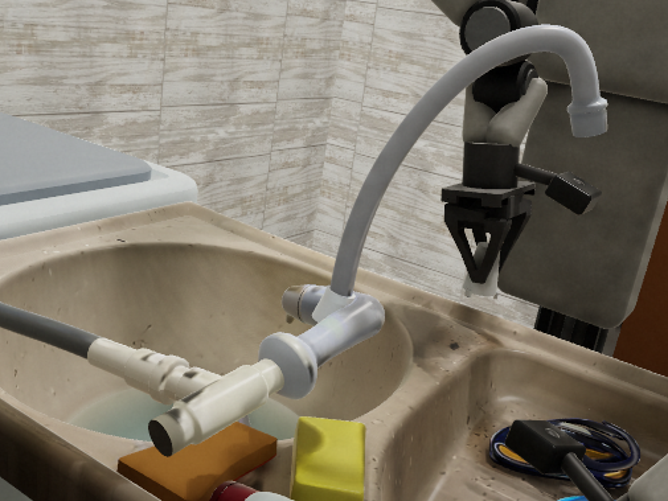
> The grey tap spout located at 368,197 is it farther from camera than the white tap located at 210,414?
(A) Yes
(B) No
A
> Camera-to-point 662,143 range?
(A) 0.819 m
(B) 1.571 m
A
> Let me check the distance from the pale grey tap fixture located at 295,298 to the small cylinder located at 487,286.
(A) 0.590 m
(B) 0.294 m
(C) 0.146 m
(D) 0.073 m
B
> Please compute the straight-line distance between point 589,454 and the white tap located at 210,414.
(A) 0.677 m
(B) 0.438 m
B
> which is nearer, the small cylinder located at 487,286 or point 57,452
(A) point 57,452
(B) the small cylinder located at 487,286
A
